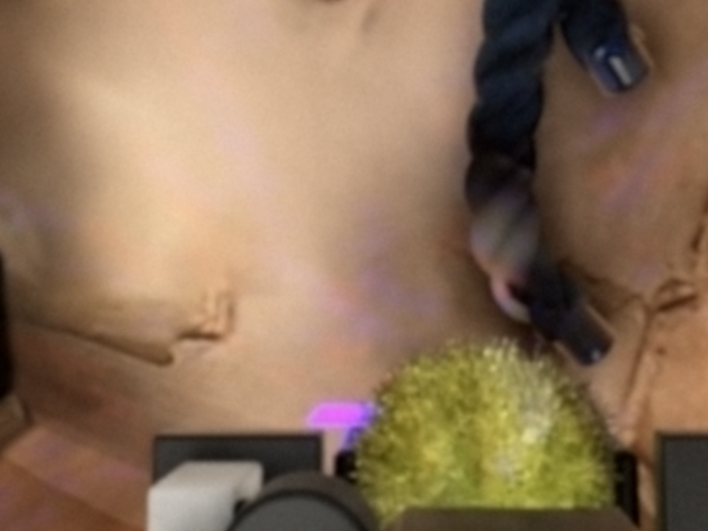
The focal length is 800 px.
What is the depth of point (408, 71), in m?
0.20
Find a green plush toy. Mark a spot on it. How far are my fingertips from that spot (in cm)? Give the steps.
Where the fingertips would meet: at (478, 475), depth ~ 15.9 cm
Green plush toy: at (462, 448), depth ~ 12.7 cm
Forward = object depth - fingertip depth = 12.7 - 15.9 = -3.2 cm
Right of the fingertips ~ -0.4 cm
Down from the fingertips ~ -1.4 cm
Total distance = sqrt(forward**2 + right**2 + down**2) = sqrt((-3.2)**2 + (-0.4)**2 + (-1.4)**2) = 3.5 cm
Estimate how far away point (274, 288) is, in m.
0.21
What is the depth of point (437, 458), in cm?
12.7
